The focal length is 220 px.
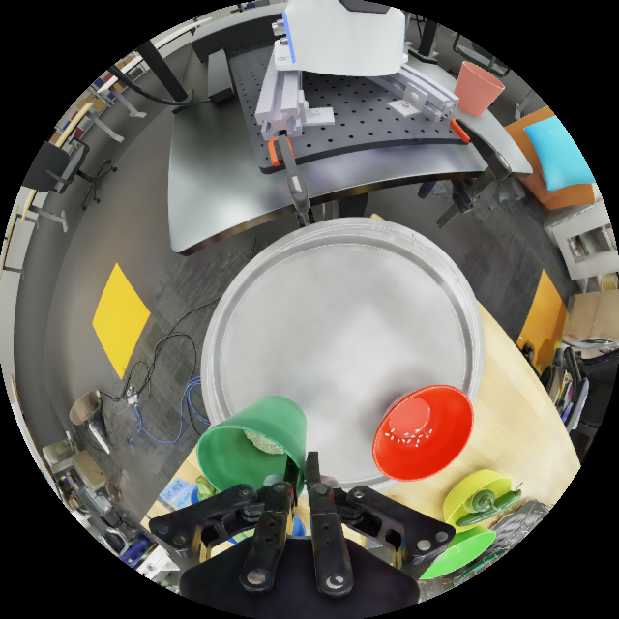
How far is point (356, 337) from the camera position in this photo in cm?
22.1

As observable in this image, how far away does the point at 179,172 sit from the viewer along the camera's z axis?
22.2cm

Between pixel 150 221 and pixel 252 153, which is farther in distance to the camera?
pixel 150 221

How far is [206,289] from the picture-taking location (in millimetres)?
1046

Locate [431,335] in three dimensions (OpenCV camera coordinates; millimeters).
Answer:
(136, 28, 213)

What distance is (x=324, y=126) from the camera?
0.633 feet

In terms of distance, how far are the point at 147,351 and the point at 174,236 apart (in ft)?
4.121

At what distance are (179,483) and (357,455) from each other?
1.001 ft

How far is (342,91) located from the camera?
19.4 centimetres

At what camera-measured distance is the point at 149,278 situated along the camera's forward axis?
1093 millimetres

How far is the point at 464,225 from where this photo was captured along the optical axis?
3.064 feet

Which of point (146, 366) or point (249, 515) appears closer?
point (249, 515)

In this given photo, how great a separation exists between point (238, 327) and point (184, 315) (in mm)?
1021

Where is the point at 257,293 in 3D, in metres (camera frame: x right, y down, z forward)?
(-0.057, -0.018, 0.233)

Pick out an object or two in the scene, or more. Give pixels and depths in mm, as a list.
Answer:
- green cup (229, 443): 150 mm
- red bowl (430, 444): 185 mm

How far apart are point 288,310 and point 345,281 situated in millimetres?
68

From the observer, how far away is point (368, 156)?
0.199 m

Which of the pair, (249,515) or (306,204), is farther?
(306,204)
